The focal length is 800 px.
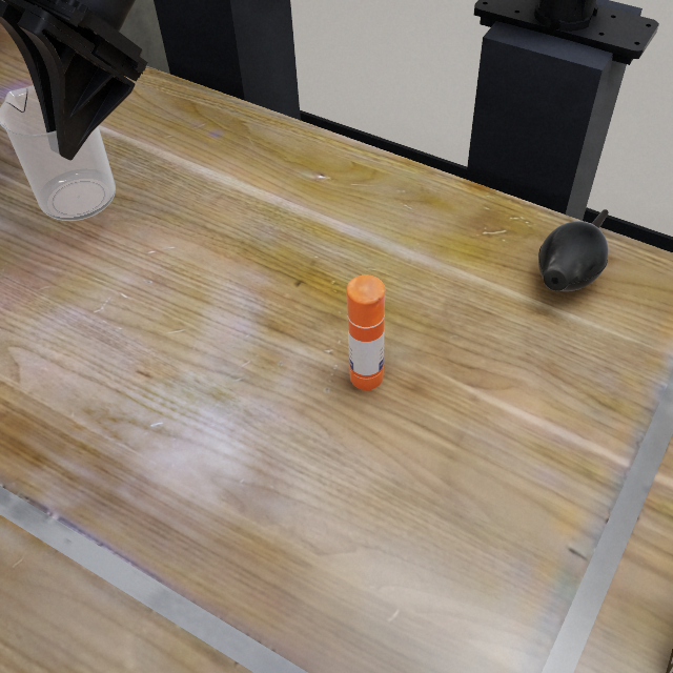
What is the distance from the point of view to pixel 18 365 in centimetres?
64.4

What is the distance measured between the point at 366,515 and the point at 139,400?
0.20 metres

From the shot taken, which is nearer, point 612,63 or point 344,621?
point 344,621

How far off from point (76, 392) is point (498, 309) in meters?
0.34

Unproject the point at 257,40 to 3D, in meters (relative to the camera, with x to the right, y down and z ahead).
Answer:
(-0.115, -0.429, 1.163)

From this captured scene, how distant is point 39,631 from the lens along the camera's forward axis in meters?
0.51

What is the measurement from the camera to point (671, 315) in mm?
652

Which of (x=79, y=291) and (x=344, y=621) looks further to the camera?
(x=79, y=291)

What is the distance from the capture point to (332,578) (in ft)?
1.73

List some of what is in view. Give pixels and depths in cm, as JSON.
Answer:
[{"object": "black air blower", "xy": [562, 267], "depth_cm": 62.4}, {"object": "orange glue stick", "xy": [366, 368], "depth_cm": 59.4}]

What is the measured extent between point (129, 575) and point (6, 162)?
469mm

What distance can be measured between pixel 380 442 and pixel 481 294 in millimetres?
166

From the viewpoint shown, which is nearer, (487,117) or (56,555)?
(56,555)

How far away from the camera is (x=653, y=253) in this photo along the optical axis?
27.36 inches

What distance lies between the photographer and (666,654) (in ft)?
1.61

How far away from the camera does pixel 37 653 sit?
50.3cm

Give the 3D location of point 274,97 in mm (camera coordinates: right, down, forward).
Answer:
(-97, -378, 1266)

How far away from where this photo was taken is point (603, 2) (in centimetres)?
94.9
